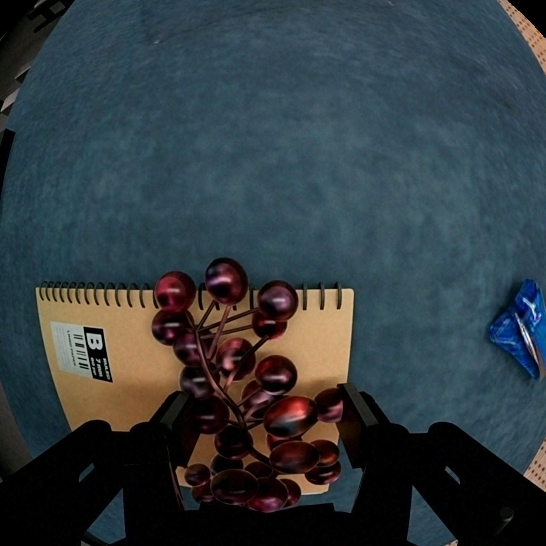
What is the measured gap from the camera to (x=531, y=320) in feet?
0.35

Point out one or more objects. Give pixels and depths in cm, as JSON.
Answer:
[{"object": "blue packet", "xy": [525, 333], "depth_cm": 10.3}]

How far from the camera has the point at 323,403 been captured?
95 mm

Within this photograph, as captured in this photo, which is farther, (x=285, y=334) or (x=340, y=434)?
(x=285, y=334)

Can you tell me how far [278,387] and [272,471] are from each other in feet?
0.17

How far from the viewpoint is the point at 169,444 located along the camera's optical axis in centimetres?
6.4

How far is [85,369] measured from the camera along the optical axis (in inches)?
4.84

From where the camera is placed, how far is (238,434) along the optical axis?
95 mm

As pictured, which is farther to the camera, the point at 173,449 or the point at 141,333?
the point at 141,333

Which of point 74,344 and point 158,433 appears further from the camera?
point 74,344

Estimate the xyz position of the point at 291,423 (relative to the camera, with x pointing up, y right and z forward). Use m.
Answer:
(-0.055, 0.007, 0.079)

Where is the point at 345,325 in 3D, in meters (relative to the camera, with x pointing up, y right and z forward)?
(-0.026, 0.036, 0.119)

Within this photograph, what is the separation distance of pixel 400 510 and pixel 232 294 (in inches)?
3.31

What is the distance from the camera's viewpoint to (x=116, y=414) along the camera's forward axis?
124mm

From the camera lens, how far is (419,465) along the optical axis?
52 mm

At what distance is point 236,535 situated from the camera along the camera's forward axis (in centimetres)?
3.0

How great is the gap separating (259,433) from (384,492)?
0.10 meters

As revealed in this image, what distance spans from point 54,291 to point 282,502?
18.4cm
